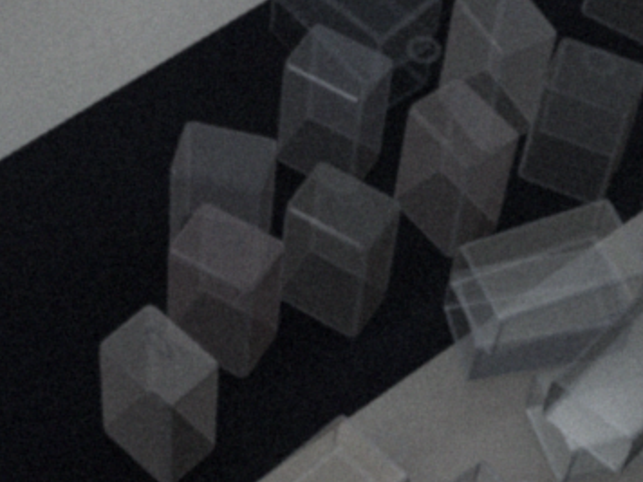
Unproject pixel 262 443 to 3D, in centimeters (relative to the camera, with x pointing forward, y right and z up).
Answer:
(88.5, -2.6, -8.9)

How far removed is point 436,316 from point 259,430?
0.101 metres

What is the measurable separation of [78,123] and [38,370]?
0.140 meters

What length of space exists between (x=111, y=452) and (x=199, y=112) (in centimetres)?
19.1

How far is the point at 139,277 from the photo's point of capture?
3.048 ft

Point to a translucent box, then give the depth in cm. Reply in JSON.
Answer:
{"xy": [445, 150], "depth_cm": 89.5}

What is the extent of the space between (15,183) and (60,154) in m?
0.027

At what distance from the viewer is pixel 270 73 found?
1.000 m

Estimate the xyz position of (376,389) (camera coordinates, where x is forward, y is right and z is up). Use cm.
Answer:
(90.4, 2.5, -6.6)

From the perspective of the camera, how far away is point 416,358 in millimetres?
915

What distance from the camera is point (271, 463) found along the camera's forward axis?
88.0 centimetres

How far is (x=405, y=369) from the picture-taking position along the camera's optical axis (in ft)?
2.989

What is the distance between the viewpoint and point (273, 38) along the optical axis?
1012 millimetres

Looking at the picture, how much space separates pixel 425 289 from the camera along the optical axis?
0.935 m

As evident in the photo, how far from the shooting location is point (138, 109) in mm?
983
